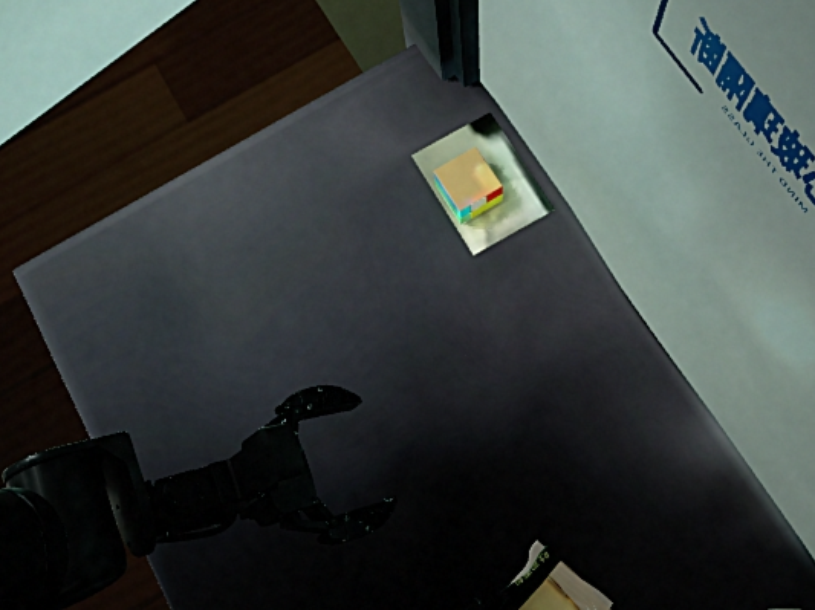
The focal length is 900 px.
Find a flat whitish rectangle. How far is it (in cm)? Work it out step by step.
Pixel: (500, 159)
Edge pixels: (452, 133), (514, 232)
Size in the image = sqrt((514 - 452)**2 + (232 - 133)**2) = 117 px
Physical size ~ 16.8 cm
Depth = focal length * physical size / size in the image = 900 * 16.8 / 117 = 129.2 cm
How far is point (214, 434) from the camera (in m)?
1.180
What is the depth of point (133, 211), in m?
1.281
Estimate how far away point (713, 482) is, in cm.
111.0
